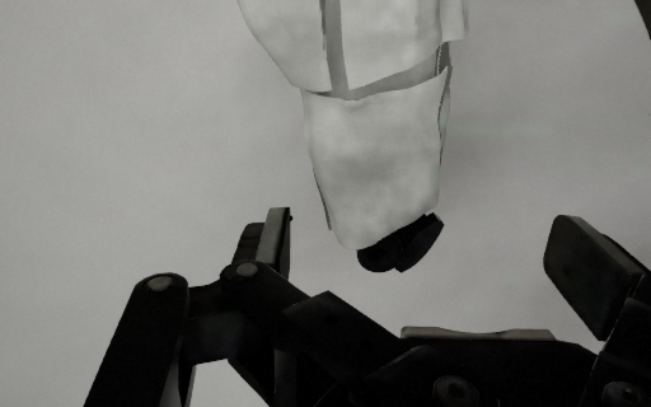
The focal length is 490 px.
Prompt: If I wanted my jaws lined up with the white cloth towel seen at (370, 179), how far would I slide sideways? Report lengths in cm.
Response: left: 1 cm

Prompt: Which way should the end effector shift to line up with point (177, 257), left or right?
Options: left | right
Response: left

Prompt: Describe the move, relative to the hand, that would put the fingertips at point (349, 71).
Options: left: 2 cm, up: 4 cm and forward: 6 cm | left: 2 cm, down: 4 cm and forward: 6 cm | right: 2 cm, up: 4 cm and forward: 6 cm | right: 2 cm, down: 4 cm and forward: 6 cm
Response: left: 2 cm, up: 4 cm and forward: 6 cm

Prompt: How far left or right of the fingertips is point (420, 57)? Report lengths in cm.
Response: right: 1 cm

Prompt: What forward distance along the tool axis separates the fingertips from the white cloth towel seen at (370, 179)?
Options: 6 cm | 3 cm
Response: 6 cm

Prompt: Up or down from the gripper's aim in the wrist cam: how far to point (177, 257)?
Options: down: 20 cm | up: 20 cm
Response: down: 20 cm

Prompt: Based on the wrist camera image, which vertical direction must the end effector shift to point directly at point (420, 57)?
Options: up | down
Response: up

